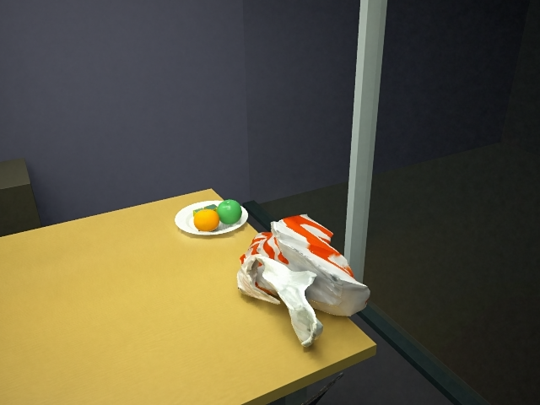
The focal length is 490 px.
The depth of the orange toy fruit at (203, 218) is 1.43m.
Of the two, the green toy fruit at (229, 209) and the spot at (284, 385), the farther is the green toy fruit at (229, 209).
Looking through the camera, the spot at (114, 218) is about 1.56m away.
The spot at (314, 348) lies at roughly 1.02m from the camera.
